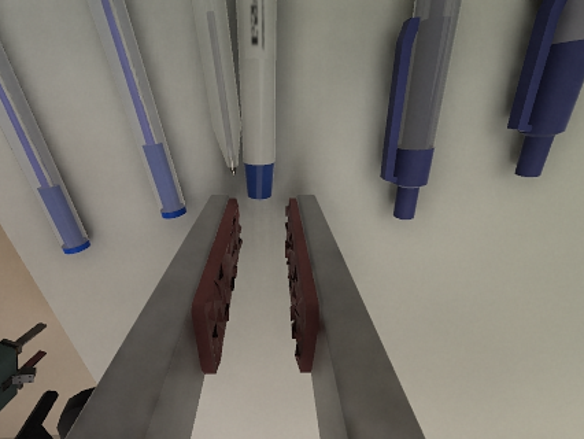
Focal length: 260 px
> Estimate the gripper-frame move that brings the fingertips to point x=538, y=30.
It's 65 millimeters right, 47 millimeters up and 6 millimeters forward.
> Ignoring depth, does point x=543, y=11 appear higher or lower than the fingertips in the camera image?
In the camera image, point x=543, y=11 appears higher than the fingertips.
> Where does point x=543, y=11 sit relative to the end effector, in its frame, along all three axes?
Head 64 millimeters right, 51 millimeters up and 6 millimeters forward.
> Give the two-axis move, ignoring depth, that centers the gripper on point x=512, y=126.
Roughly 67 millimeters right and 26 millimeters up.
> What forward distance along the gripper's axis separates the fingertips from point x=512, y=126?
5 millimeters along the approach axis.
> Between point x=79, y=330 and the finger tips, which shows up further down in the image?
In the image, point x=79, y=330 appears further down.
